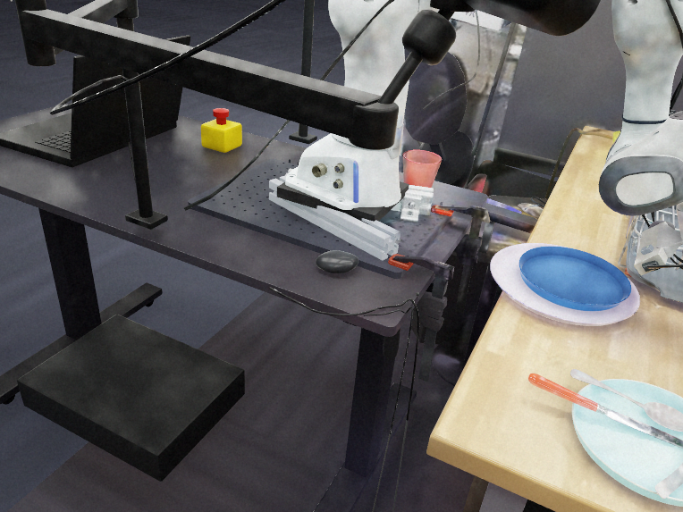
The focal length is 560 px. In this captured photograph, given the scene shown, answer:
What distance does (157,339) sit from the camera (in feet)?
5.597

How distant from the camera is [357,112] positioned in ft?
1.045

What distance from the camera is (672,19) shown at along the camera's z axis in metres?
0.683

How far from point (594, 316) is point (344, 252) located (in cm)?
41.8

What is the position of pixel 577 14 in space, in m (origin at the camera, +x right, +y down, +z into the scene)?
(0.106, -0.108, 0.251)

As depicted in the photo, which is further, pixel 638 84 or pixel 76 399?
pixel 76 399

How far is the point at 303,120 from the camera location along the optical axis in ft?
1.134

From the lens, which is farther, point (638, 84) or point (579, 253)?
point (579, 253)

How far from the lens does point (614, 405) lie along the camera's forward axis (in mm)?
729

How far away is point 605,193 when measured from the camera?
0.803 m

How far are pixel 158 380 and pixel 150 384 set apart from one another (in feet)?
0.083

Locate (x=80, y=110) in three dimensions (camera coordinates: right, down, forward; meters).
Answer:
(-0.538, -0.300, 1.152)

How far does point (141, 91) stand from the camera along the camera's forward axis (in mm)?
1294

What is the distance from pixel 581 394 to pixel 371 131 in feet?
1.825

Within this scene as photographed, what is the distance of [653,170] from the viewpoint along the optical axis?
0.748 m

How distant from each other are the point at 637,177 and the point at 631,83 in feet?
0.538

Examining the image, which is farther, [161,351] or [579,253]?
[161,351]
